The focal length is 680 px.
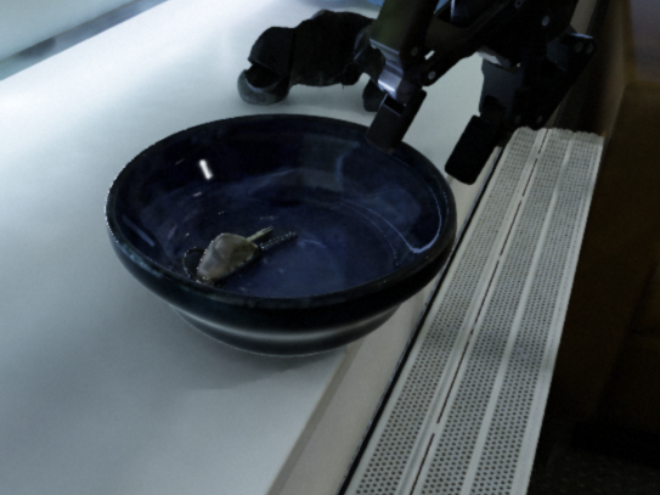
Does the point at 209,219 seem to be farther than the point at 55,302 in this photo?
Yes

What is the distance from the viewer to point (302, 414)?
327mm

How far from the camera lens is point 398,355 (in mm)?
588

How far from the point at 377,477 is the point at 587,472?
2.829 feet

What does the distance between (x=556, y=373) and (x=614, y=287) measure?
199 millimetres

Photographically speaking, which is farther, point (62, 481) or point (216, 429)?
point (216, 429)

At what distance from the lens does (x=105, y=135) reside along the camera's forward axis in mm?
577

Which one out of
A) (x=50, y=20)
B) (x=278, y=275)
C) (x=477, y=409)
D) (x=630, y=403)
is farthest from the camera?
(x=630, y=403)

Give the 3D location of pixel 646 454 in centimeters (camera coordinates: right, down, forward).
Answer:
(54.5, 35.9, 122.1)

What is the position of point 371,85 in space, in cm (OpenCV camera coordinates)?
(3.6, -14.2, 60.9)

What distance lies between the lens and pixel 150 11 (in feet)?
2.868

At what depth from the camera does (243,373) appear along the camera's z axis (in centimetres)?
34.8

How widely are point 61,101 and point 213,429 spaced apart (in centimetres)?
43.9

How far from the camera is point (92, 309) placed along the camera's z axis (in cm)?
38.8

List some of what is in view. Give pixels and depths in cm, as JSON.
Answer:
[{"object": "keychain", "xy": [232, 249], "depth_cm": 39.4}]

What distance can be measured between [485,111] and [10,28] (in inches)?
16.36

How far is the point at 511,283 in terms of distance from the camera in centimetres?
68.7

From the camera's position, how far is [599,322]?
1.076m
